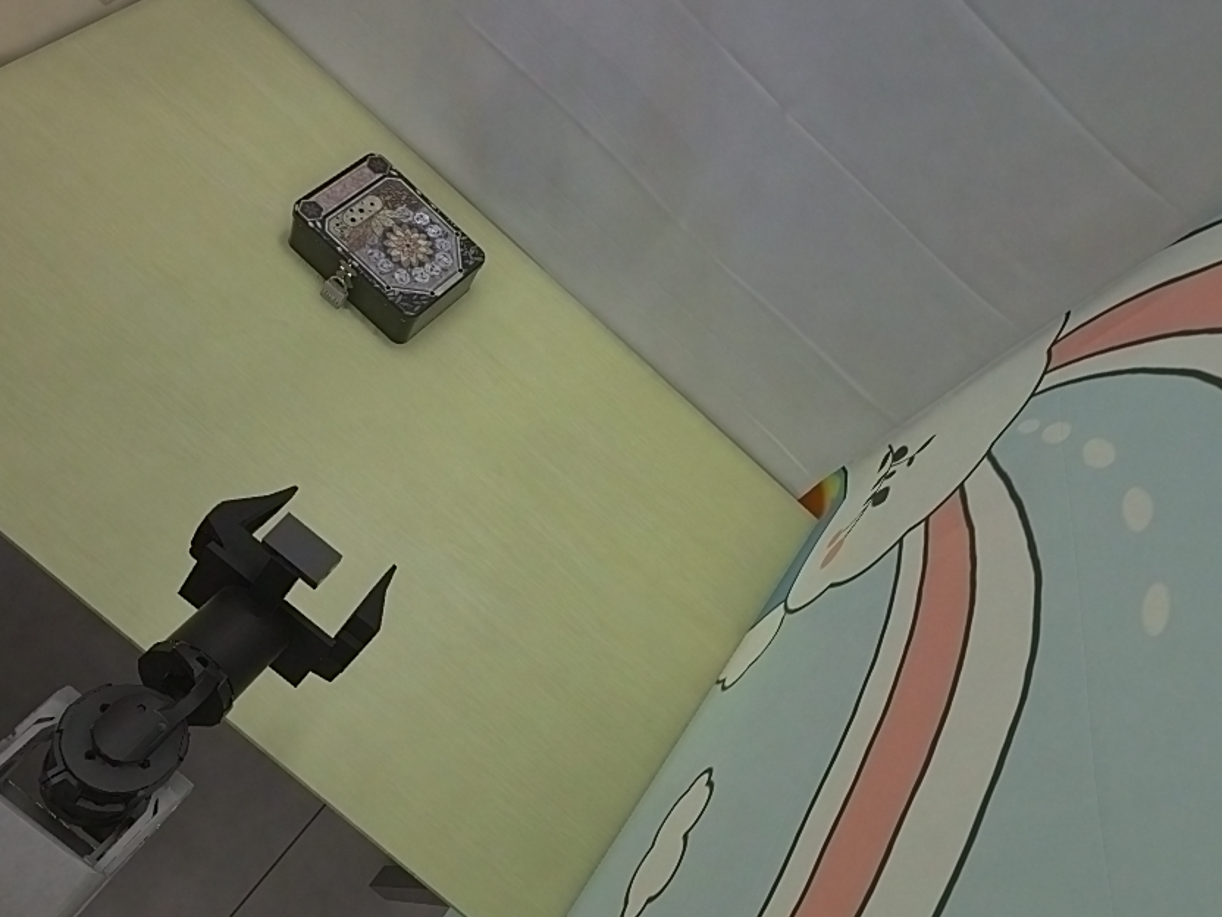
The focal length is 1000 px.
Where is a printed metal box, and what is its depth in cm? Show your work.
Location: (384, 265)
Opposite edges: (319, 185), (448, 307)
Apparent size = √((448 - 319)² + (307 - 185)²) = 178 px
Physical size ≈ 18.2 cm
Distance = focal length × physical size / apparent size = 1000 × 18.2 / 178 = 102.2 cm
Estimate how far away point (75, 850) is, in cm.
57.3
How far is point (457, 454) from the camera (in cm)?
108.2
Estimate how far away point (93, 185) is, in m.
1.020
